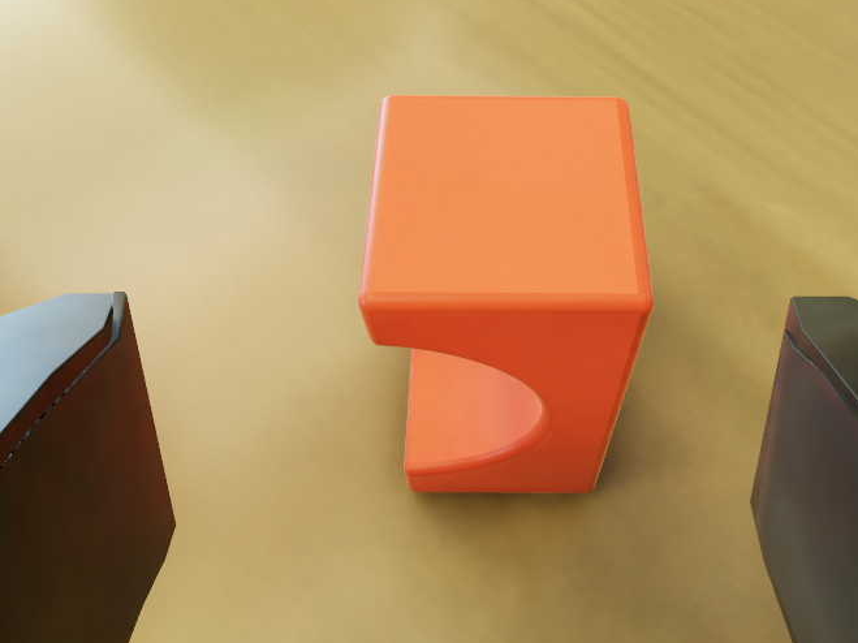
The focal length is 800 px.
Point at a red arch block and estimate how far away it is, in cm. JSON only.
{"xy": [546, 237], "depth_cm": 8.3}
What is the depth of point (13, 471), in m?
0.05
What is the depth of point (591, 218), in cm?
8.5
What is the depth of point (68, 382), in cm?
5.6
